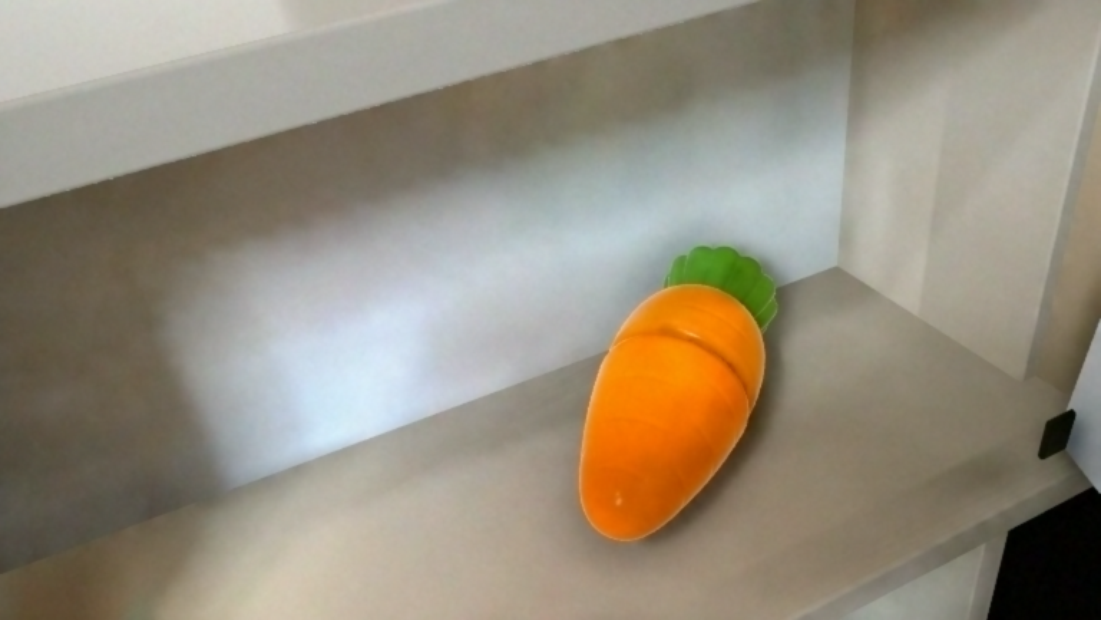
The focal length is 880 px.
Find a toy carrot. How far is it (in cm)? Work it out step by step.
Position in the image: (637, 431)
Edge pixels: (603, 359), (744, 429)
Span in pixels = sqrt((744 - 603)**2 + (429 - 359)**2) = 157 px
Physical span ~ 3.7 cm
Depth = focal length * physical span / span in pixels = 880 * 3.7 / 157 = 20.7 cm
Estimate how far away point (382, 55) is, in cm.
10.1
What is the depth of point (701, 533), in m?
0.205
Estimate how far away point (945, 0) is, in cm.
21.5
